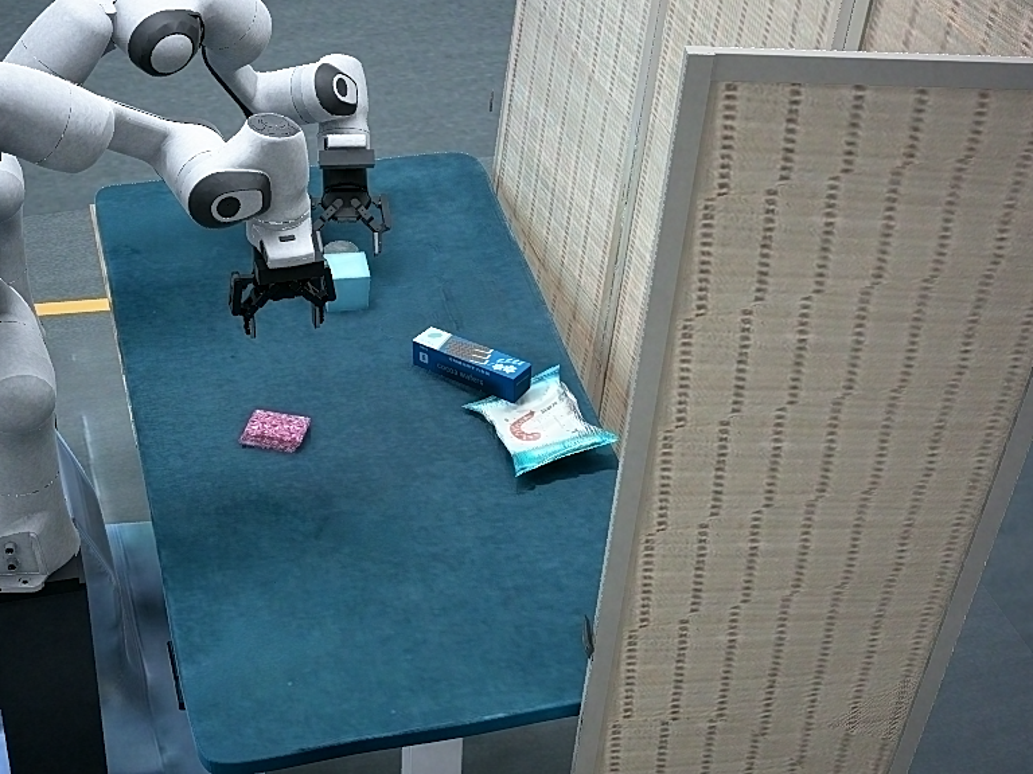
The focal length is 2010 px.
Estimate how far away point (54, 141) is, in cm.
244.0
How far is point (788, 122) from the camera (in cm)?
216.2
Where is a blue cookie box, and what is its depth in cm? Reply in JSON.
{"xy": [506, 370], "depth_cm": 311.8}
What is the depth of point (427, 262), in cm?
346.4
